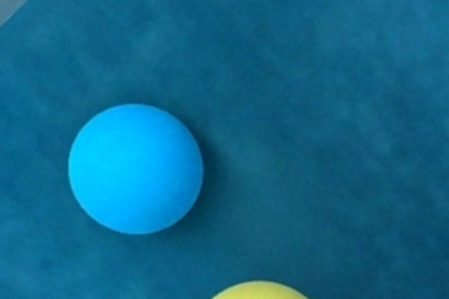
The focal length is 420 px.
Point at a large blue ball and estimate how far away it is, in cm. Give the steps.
Pixel: (119, 147)
Edge pixels: (68, 169), (203, 169)
Apparent size = 203 - 68 = 135 px
Real size ≈ 6.0 cm
Depth = focal length * real size / apparent size = 420 * 6.0 / 135 = 18.7 cm
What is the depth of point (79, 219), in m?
0.243
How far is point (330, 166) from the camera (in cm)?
23.9
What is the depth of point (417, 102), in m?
0.234
